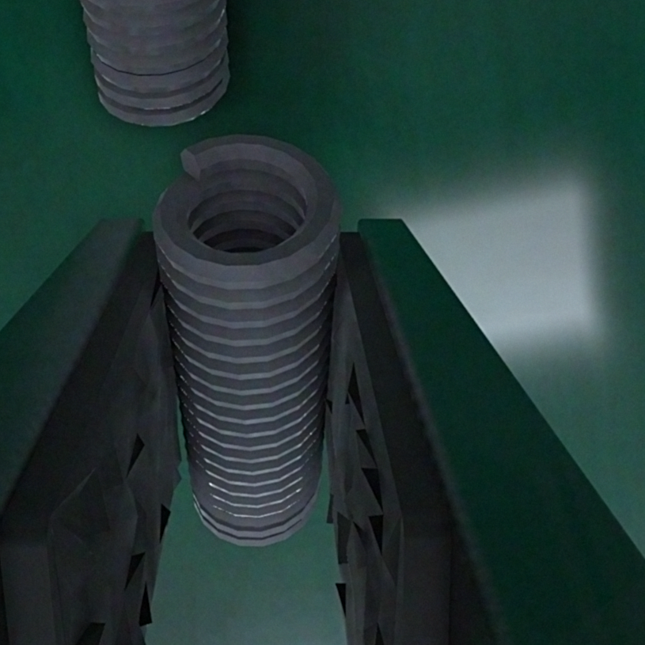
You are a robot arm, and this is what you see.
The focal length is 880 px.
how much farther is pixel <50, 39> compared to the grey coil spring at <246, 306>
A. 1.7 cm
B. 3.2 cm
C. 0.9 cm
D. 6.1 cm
B.
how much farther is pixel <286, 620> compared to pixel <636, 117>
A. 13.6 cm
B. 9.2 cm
A.
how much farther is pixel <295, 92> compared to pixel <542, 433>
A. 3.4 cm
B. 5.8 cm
B.
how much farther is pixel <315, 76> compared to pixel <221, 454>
2.2 cm
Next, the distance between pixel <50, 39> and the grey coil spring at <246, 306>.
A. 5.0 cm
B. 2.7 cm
A.
